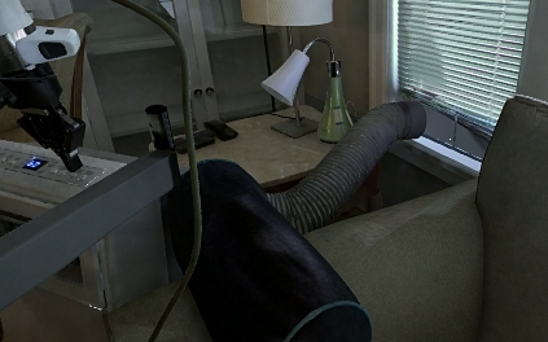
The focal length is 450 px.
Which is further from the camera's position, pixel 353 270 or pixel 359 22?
pixel 359 22

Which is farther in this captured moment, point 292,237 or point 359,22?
point 359,22

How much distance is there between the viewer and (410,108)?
56.74 inches

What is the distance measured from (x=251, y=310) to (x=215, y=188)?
0.798 feet

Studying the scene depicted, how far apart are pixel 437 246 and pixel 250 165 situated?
2.527ft

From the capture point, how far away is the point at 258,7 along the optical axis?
140.7 centimetres

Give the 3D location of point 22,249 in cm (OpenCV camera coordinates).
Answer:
(-11.3, 3.6, 22.4)

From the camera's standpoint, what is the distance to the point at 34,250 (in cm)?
22.9

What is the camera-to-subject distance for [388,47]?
1.625m

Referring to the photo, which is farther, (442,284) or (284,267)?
(442,284)

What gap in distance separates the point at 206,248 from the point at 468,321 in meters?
0.462

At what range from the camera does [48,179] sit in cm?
83.0

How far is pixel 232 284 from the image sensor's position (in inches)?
20.46

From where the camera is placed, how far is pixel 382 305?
672 mm

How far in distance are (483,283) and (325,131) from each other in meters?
0.851

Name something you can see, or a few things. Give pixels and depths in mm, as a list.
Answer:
- grey exhaust hose (320,205): 1112 mm
- green desk lamp (283,84): 1314 mm

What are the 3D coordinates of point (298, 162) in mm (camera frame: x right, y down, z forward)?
(83, -24, 1399)

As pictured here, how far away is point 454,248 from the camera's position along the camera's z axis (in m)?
0.749
